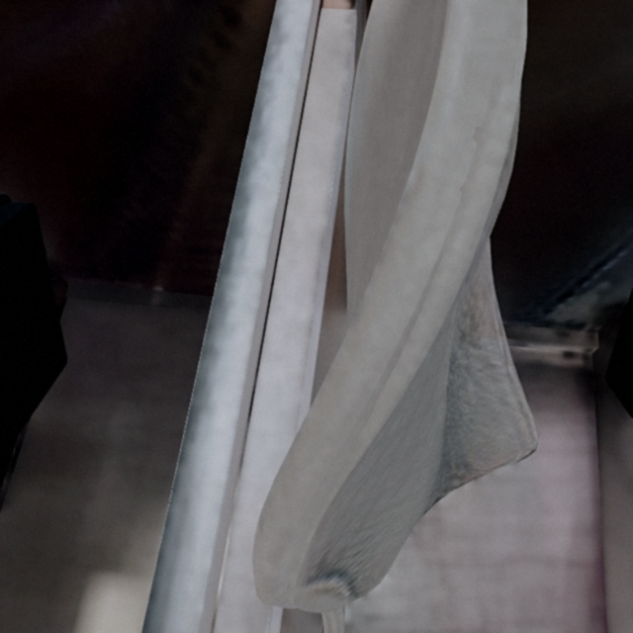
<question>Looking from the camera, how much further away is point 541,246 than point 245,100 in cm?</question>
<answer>10.2 cm.</answer>
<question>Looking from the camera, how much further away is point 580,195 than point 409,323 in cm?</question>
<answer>33.2 cm.</answer>
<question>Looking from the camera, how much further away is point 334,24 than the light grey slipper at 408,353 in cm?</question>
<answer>15.3 cm.</answer>
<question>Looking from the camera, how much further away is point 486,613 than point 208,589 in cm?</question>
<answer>36.1 cm.</answer>
